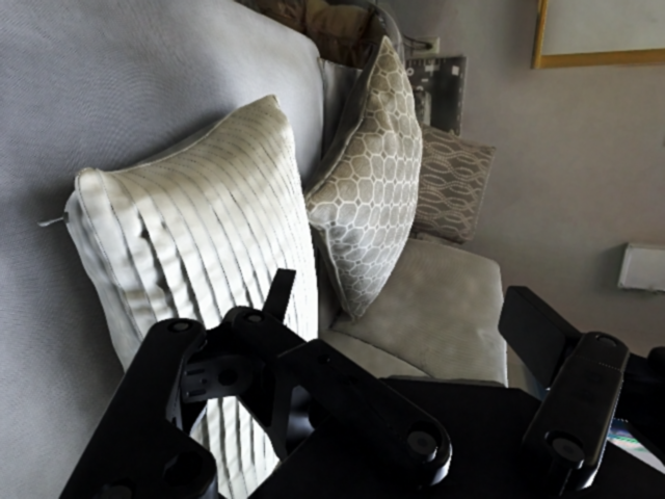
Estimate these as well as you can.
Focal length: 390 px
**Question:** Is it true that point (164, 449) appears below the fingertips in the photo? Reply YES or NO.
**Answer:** YES

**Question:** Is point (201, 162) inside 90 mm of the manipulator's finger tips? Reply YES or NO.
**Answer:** NO

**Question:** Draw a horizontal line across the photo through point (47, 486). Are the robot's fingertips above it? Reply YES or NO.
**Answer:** YES

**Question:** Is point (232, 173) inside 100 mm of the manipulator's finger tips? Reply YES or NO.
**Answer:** NO

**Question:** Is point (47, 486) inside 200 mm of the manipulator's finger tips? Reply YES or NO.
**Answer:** NO

